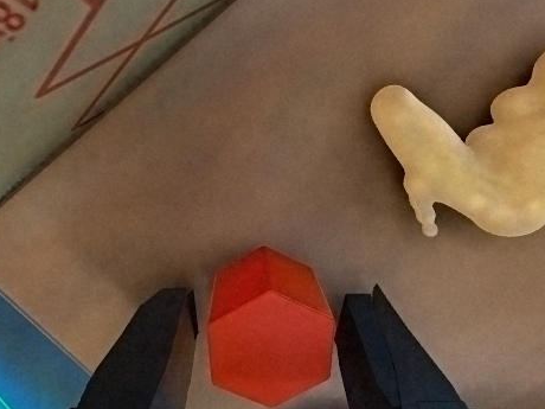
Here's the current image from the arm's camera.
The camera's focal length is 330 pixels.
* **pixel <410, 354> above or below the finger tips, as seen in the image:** Below.
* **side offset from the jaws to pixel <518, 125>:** 0.061 meters right.
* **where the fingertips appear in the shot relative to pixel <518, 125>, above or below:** Below.
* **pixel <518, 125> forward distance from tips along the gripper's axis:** 0.008 meters.
